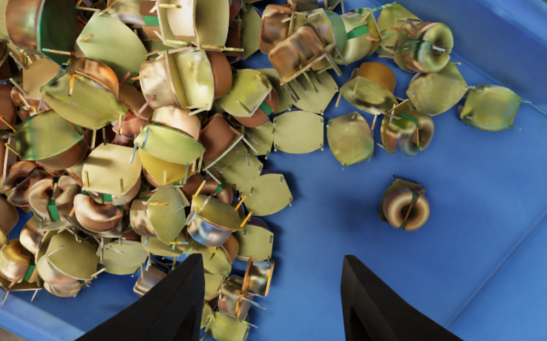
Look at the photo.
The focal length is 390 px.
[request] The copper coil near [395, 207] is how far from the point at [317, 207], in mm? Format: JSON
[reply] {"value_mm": 56}
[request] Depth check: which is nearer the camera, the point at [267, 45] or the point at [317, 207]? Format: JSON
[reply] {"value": "point at [267, 45]"}
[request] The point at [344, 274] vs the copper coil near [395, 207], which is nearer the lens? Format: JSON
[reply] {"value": "point at [344, 274]"}
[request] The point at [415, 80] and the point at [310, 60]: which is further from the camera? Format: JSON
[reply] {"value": "point at [415, 80]"}
